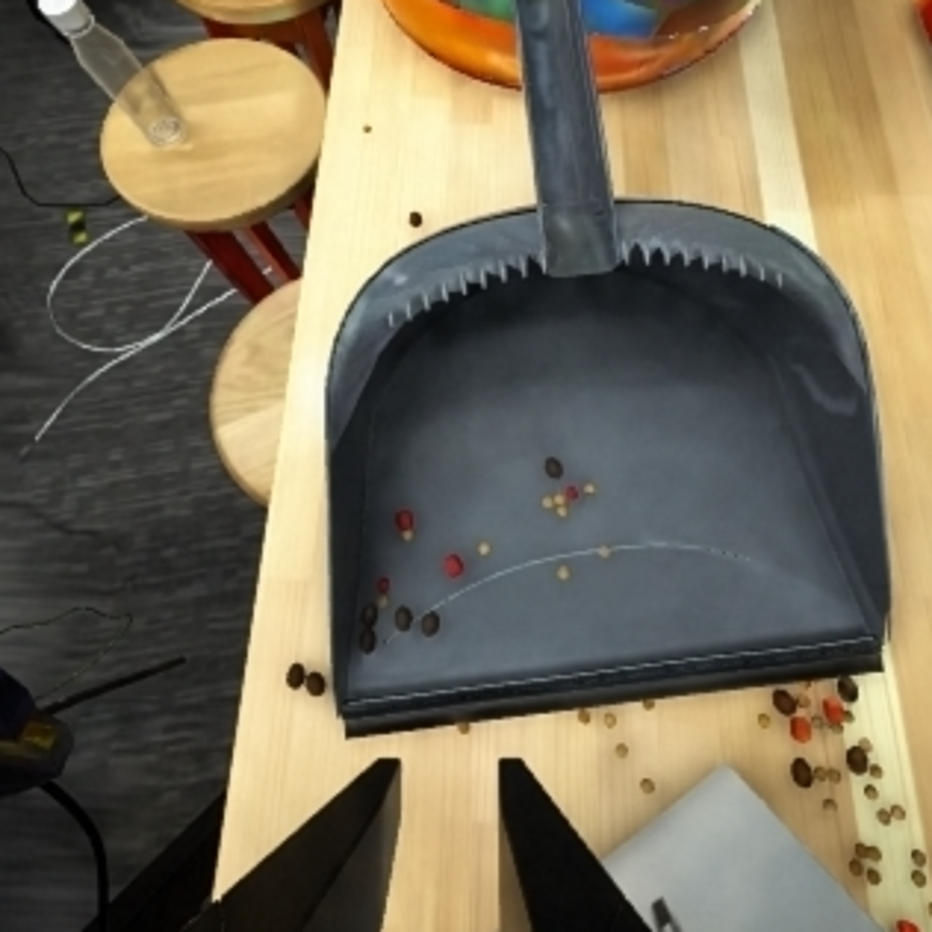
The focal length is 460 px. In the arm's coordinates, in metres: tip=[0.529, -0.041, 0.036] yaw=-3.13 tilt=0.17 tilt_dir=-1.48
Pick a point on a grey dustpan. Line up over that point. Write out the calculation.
Grey dustpan: pixel (759, 423)
Going straight down, the gripper lands at: (479, 631)
Gap right in the picture ≈ 0.137 m
Gap up in the picture ≈ 0.094 m
Picture right, in the arm's axes = (cos(yaw), sin(yaw)) = (cos(-3.13), sin(-3.13)) = (-1.000, -0.012)
Picture up, in the arm's axes = (-sin(yaw), cos(yaw)) = (0.012, -1.000)
Move = gap right · picture right + gap up · picture up = 0.137 · (-1.000, -0.012) + 0.094 · (0.012, -1.000) = (-0.136, -0.096) m
Goal = tip + move = (0.529, -0.041) + (-0.136, -0.096) = (0.393, -0.137) m
Length of the move = √((-0.136)² + (-0.096)²) = 0.166 m
Lined up already (within 0.02 m)? 0.166 ≥ 0.02, so no
